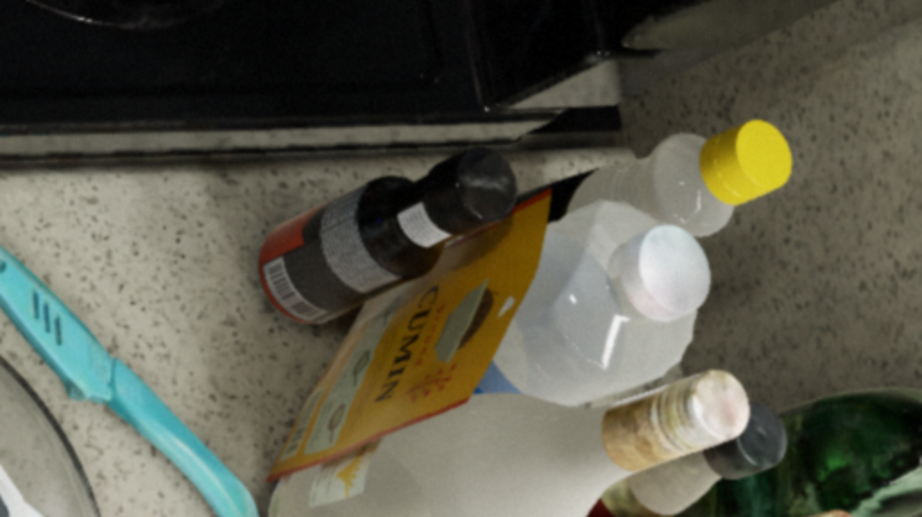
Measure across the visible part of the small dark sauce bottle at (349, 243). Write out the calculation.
Physical size ≈ 5.0 cm
Opposite edges: (329, 201), (375, 296)
Apparent size = √((375 - 329)² + (296 - 201)²) = 106 px
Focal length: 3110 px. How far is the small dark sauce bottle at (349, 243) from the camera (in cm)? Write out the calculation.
Depth = focal length · physical size / apparent size = 3110 · 5.0 / 106 = 146.7 cm
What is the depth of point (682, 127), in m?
1.61
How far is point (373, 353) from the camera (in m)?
1.46
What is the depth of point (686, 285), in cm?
135.6
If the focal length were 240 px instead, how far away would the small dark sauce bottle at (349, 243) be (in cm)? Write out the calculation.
Depth = focal length · physical size / apparent size = 240 · 5.0 / 106 = 11.3 cm
